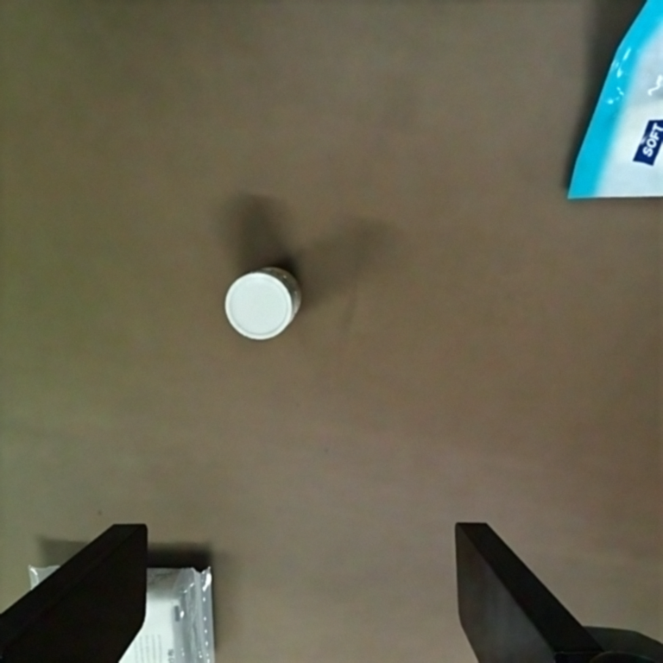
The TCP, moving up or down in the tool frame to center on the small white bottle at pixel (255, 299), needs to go 7 centimetres up.
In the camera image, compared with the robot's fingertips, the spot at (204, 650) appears lower.
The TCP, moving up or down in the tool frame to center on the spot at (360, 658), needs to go 18 centimetres down.
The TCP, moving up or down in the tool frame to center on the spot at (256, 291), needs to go 7 centimetres up.
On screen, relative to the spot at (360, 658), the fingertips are higher.
